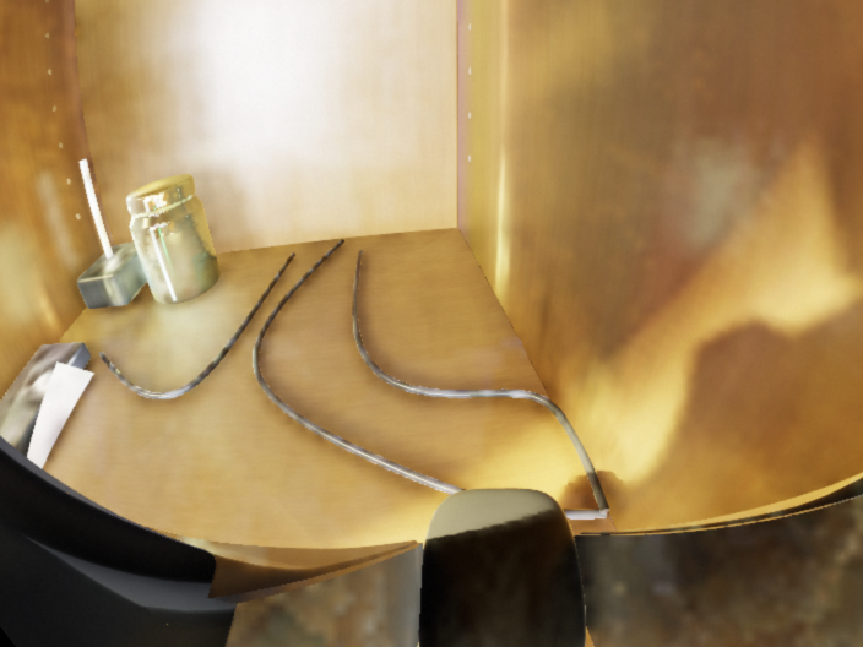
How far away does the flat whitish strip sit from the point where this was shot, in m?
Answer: 0.119 m or so.
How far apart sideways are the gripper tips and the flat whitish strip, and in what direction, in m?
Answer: 0.225 m to the left, approximately.
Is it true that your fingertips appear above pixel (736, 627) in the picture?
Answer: Yes.
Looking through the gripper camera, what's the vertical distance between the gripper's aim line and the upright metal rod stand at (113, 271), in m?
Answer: Offset is 0.049 m up.
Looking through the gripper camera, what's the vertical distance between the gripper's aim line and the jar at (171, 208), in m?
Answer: Offset is 0.090 m up.
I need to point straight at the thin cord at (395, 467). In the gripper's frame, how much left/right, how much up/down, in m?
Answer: In the gripper's frame, pointing the fingers straight at the thin cord at (395, 467) calls for a shift of 0.030 m to the left and 0.017 m down.
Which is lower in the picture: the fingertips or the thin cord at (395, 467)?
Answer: In the picture, the fingertips appear lower than the thin cord at (395, 467).
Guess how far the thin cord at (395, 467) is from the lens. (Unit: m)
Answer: 0.133 m, roughly.
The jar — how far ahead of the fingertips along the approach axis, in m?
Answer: Something like 0.153 m.
